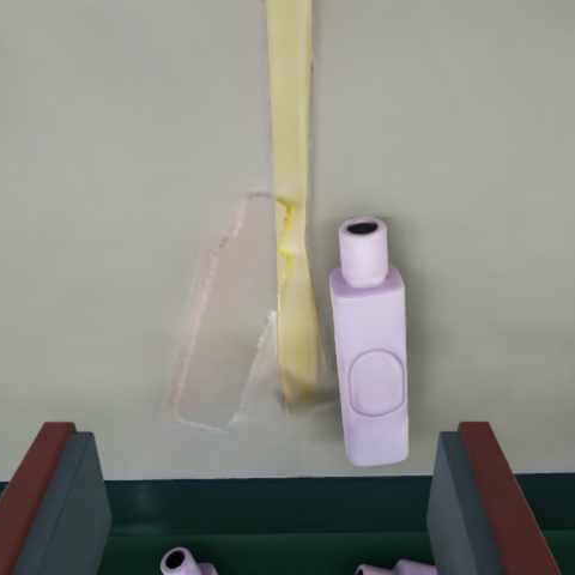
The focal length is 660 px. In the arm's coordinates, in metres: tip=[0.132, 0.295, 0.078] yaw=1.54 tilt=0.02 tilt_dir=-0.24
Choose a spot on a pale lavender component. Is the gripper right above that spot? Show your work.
Pale lavender component: at (364, 342)
Going straight down, the gripper lands at: (276, 302)
Error right in the picture ≈ 0.018 m
Error up in the picture ≈ 0.000 m
Picture right, in the arm's axes = (cos(yaw), sin(yaw)) = (cos(1.54), sin(1.54)) = (0.031, 1.000)
Picture up, in the arm's axes = (-sin(yaw), cos(yaw)) = (-1.000, 0.031)
Move = error right × picture right + error up × picture up = 0.018 × (0.031, 1.000) + 0.000 × (-1.000, 0.031) = (0.001, 0.018) m
New position = tip + move = (0.132, 0.295) + (0.001, 0.018) = (0.133, 0.313) m
Length of the move = √(0.001² + 0.018²) = 0.018 m
Lined up (within 0.02 m)? 0.018 < 0.02, so yes
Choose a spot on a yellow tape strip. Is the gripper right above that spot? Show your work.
Yellow tape strip: at (300, 383)
Going straight down, the gripper lands at: (276, 302)
Error right in the picture ≈ 0.005 m
Error up in the picture ≈ -0.022 m
Picture right, in the arm's axes = (cos(yaw), sin(yaw)) = (cos(1.54), sin(1.54)) = (0.031, 1.000)
Picture up, in the arm's axes = (-sin(yaw), cos(yaw)) = (-1.000, 0.031)
Move = error right × picture right + error up × picture up = 0.005 × (0.031, 1.000) + (-0.022) × (-1.000, 0.031) = (0.022, 0.004) m
New position = tip + move = (0.132, 0.295) + (0.022, 0.004) = (0.154, 0.299) m
Length of the move = √(0.022² + 0.004²) = 0.022 m
Lined up (within 0.02 m)? 0.022 ≥ 0.02, so no
